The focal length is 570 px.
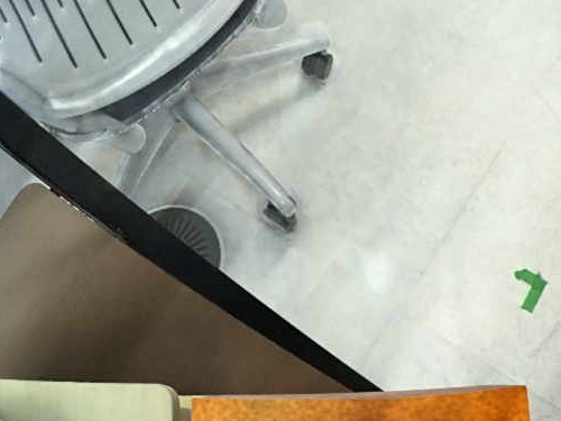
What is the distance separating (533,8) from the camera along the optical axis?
4.021ft

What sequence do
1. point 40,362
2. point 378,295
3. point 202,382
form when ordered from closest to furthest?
1. point 202,382
2. point 40,362
3. point 378,295

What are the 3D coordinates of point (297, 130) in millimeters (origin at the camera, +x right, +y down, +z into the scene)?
(36, -169, 1189)

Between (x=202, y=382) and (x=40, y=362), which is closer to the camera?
(x=202, y=382)

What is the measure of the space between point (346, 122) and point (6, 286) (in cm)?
90.5

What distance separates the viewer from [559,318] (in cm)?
96.0

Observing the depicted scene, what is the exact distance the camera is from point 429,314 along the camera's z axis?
100.5 cm

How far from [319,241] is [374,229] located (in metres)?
0.109

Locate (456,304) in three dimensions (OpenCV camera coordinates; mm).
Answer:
(325, 175, 1004)

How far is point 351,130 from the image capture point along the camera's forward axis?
1.170 m

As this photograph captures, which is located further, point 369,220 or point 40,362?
point 369,220

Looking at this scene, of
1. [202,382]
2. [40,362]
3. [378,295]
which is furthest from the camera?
[378,295]

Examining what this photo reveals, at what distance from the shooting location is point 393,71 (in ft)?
3.969

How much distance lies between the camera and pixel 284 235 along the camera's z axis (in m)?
1.108

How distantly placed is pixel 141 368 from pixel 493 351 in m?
0.802

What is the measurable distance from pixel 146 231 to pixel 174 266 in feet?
0.132

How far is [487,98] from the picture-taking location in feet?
3.777

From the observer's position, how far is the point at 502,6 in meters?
1.239

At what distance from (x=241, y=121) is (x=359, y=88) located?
10.48 inches

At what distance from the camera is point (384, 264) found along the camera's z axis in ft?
3.459

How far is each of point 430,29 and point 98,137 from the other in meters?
0.817

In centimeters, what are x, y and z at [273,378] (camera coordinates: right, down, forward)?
(-0.5, 9.7, 31.9)
